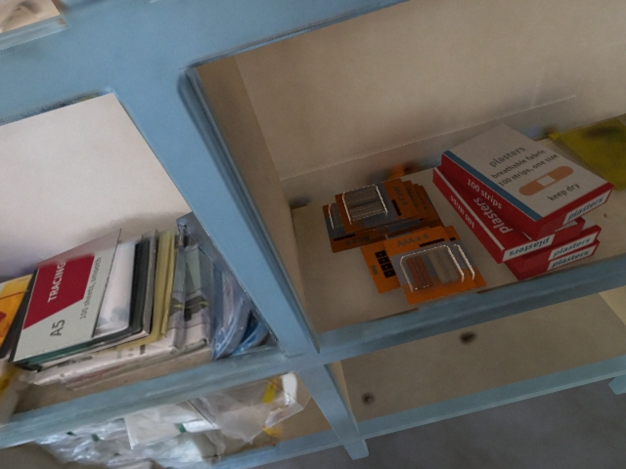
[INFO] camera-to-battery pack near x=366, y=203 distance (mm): 531
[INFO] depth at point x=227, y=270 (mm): 485
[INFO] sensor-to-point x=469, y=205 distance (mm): 455
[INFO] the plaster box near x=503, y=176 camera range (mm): 440
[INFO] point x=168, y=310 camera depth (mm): 491
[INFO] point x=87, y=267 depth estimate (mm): 528
